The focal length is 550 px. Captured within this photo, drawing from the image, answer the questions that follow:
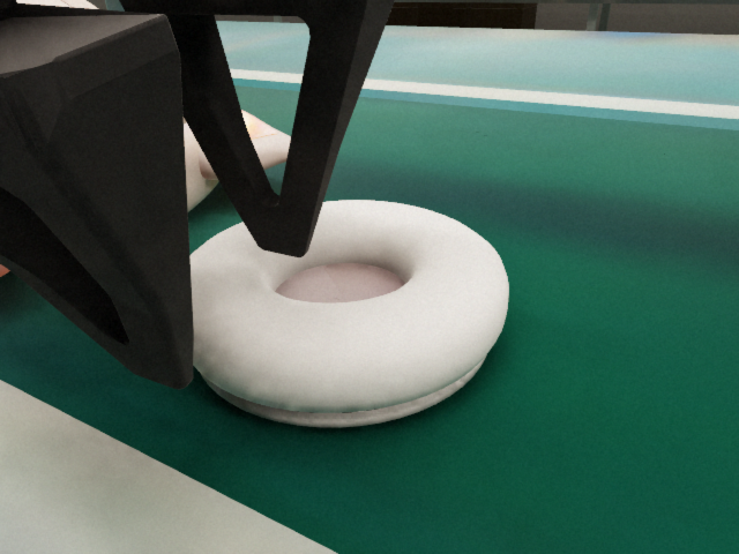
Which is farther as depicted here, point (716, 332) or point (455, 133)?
point (455, 133)

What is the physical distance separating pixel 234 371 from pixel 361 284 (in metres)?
0.056

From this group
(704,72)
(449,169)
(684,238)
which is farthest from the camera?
(704,72)

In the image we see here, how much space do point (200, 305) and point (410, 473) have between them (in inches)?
2.51

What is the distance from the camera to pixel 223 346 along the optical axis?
0.412ft

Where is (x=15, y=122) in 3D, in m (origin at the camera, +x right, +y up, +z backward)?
(-0.031, 0.013, -0.048)

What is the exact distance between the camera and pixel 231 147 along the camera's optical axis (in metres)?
0.134

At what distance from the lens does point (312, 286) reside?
16.9cm

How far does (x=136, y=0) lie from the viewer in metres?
0.122

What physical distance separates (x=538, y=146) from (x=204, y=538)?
0.297 metres

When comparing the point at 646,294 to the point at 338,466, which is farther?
the point at 646,294

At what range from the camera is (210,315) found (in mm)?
132

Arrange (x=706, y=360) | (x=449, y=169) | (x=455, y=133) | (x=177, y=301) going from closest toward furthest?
(x=177, y=301)
(x=706, y=360)
(x=449, y=169)
(x=455, y=133)

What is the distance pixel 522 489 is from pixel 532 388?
3.4cm

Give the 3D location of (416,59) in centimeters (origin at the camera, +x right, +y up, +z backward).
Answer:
(5.2, 24.3, -61.6)

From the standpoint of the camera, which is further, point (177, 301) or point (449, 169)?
point (449, 169)

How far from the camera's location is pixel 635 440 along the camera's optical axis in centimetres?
12.8

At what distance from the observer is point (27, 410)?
132 mm

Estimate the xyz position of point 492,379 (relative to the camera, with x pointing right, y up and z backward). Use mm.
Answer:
(33, -27, -148)

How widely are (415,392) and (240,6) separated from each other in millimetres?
90

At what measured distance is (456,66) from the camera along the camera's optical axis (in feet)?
1.863

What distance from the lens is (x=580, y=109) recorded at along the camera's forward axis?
0.395 metres

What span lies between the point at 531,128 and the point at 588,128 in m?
0.037
